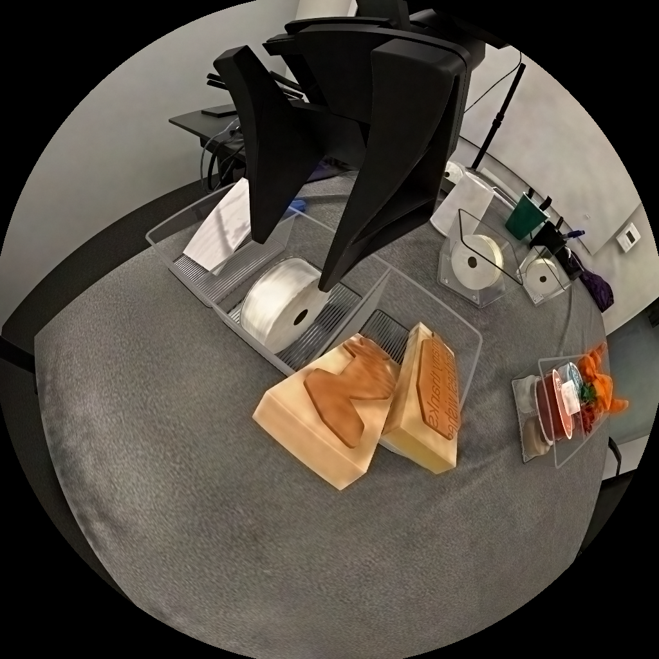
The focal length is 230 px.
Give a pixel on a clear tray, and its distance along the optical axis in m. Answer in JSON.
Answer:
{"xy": [461, 263], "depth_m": 0.235}

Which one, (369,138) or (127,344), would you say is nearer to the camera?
(369,138)

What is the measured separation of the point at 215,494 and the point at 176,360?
0.405 feet

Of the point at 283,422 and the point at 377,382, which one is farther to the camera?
the point at 377,382

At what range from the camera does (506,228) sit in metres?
0.47

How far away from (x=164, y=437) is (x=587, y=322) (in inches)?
39.49

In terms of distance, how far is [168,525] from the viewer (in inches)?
4.37

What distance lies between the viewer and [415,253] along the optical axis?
0.31 metres

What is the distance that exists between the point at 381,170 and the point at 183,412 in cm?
21.3

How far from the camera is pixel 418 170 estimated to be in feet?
0.26

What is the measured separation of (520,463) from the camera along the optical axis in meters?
0.19

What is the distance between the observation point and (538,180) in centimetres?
56.5

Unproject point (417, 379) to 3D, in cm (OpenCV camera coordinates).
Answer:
(5.9, 3.4, 14.7)

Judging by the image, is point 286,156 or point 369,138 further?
point 286,156

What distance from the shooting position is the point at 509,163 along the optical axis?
0.63m

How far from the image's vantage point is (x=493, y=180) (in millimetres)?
741

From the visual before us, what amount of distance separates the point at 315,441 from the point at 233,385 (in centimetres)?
12.7

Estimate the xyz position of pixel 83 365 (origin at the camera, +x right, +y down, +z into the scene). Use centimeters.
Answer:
(-26.9, 4.0, 14.9)
